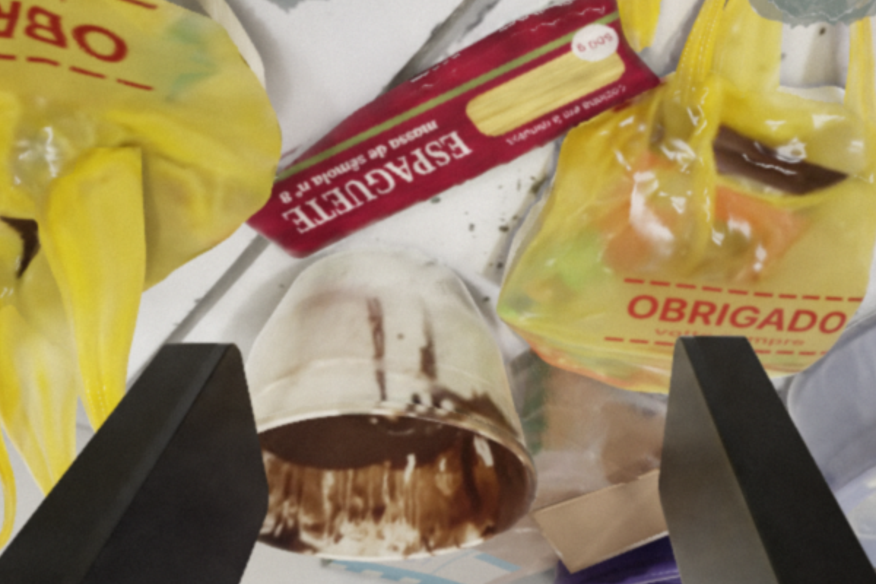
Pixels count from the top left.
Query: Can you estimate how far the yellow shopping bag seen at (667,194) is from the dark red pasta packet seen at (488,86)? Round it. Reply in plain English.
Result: Roughly 12 cm in a straight line.
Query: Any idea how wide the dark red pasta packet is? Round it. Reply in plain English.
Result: About 7 cm.
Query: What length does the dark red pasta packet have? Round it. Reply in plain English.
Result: Roughly 26 cm at its longest.
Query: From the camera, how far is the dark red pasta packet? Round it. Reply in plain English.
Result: 43 cm, roughly.
